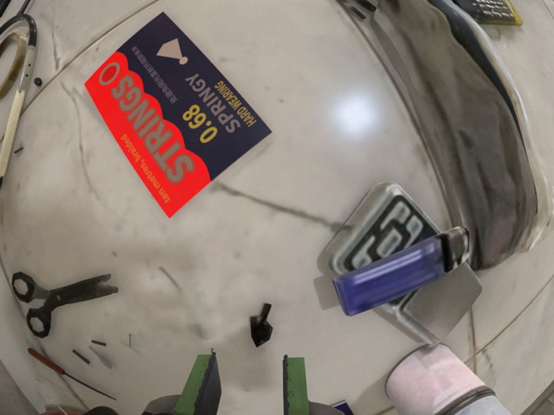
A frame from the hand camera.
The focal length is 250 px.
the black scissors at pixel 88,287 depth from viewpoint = 0.145 m
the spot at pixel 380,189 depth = 0.134 m
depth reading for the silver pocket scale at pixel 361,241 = 0.132 m
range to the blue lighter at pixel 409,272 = 0.124 m
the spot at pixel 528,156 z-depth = 0.112 m
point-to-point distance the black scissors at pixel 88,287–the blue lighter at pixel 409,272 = 0.215 m
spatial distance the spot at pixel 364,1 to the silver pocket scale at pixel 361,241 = 0.171 m
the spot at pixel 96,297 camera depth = 0.148 m
